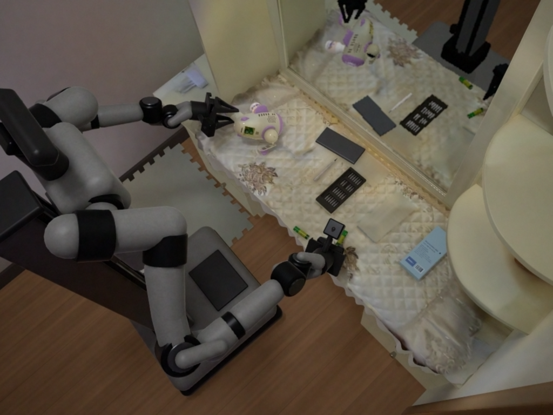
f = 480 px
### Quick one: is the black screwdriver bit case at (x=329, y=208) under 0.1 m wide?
Yes.

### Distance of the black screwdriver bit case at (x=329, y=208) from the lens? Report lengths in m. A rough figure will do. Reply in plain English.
Roughly 1.4 m.

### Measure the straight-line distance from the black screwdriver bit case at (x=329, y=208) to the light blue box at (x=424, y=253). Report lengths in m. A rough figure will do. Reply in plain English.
Somewhere around 0.3 m.

